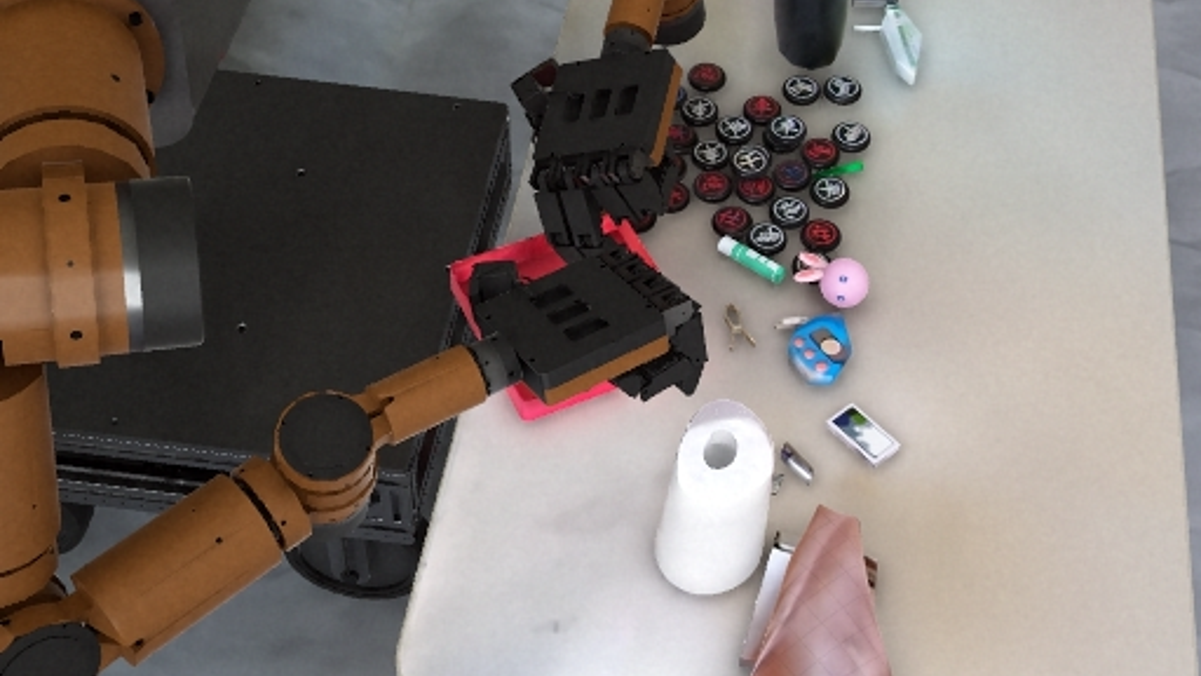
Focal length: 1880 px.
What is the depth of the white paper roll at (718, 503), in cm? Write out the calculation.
Physical size ~ 17.6 cm
Edges: (696, 593), (743, 406)
Size in pixels = sqrt((743 - 696)**2 + (593 - 406)**2) = 193 px
Distance from the camera = focal length * physical size / size in pixels = 1880 * 17.6 / 193 = 171.4 cm
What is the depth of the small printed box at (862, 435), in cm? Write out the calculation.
Physical size ~ 6.9 cm
Edges: (837, 413), (888, 457)
Size in pixels = sqrt((888 - 837)**2 + (457 - 413)**2) = 67 px
Distance from the camera = focal length * physical size / size in pixels = 1880 * 6.9 / 67 = 193.6 cm
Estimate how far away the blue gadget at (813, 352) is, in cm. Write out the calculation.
Physical size ~ 6.3 cm
Edges: (792, 359), (850, 342)
Size in pixels = sqrt((850 - 792)**2 + (359 - 342)**2) = 60 px
Distance from the camera = focal length * physical size / size in pixels = 1880 * 6.3 / 60 = 197.4 cm
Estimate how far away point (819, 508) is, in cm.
172.5
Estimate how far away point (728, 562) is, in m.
1.69
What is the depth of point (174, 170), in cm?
212.8
